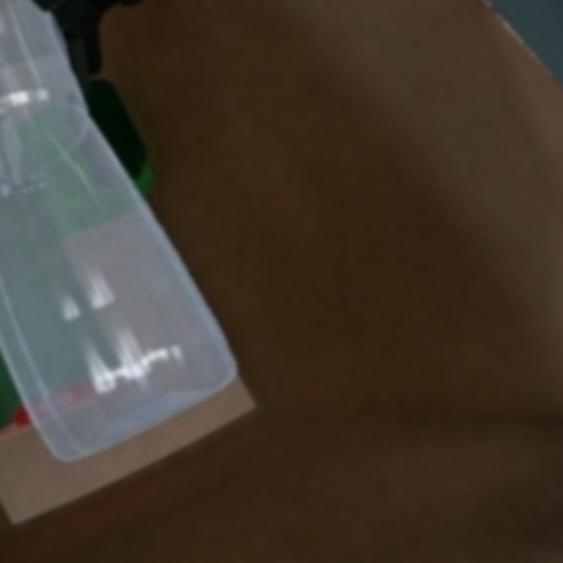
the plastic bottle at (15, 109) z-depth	5.5in
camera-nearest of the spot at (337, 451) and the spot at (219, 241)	the spot at (337, 451)
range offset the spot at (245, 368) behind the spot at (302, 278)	4.3in
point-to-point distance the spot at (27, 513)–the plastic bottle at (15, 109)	8.1in
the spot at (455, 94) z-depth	3.4in
